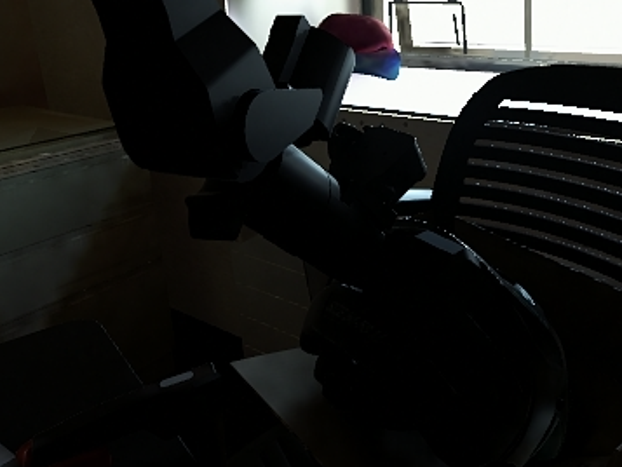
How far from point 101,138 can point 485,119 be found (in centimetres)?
95.4

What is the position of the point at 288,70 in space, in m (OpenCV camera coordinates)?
(-0.012, -0.098, 0.342)

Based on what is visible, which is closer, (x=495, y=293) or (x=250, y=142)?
(x=250, y=142)

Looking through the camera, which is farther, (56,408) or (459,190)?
(459,190)

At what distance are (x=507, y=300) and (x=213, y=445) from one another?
230 mm

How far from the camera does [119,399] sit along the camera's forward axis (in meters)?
0.331

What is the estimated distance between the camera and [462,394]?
42.9 centimetres

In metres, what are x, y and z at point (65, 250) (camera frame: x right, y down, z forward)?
(-0.522, 0.029, 1.348)

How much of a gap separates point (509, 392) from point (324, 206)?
0.204 m

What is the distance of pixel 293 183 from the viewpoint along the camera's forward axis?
33.4 cm

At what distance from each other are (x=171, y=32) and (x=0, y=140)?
1263mm

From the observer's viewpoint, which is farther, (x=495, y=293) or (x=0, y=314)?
(x=0, y=314)

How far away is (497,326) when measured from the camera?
433mm

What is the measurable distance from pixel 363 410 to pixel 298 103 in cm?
25.2

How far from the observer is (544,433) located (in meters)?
0.491

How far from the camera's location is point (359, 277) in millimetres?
461

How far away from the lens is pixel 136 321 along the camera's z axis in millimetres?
1536

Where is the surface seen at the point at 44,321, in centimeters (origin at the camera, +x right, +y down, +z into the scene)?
(-56.1, 18.2, 135.7)

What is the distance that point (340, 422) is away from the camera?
52.4 cm

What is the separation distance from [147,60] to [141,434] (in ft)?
0.721

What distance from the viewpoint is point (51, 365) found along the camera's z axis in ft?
1.438

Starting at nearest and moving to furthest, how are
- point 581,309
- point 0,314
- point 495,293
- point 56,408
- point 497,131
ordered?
point 56,408 < point 495,293 < point 581,309 < point 497,131 < point 0,314

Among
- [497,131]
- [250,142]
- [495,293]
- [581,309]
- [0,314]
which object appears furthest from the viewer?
[0,314]
